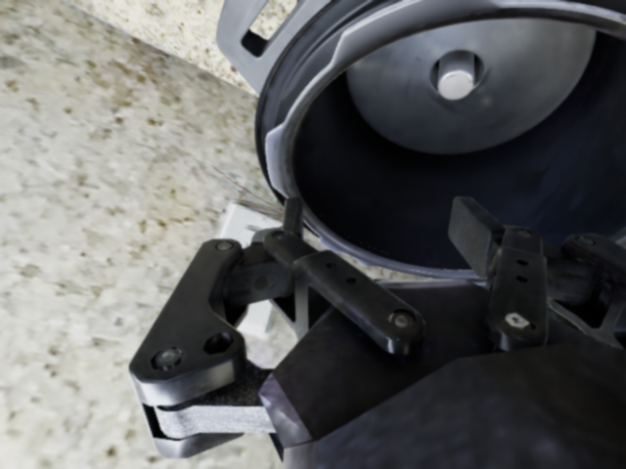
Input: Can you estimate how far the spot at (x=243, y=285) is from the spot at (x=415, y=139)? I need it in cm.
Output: 24.6 centimetres.
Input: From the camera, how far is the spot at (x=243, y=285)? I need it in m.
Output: 0.120 metres.
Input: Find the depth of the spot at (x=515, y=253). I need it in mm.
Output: 103 millimetres.
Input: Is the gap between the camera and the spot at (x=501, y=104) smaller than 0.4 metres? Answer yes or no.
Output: Yes.
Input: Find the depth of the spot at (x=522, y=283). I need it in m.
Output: 0.091 metres.
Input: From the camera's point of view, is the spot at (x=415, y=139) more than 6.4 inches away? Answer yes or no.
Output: Yes.
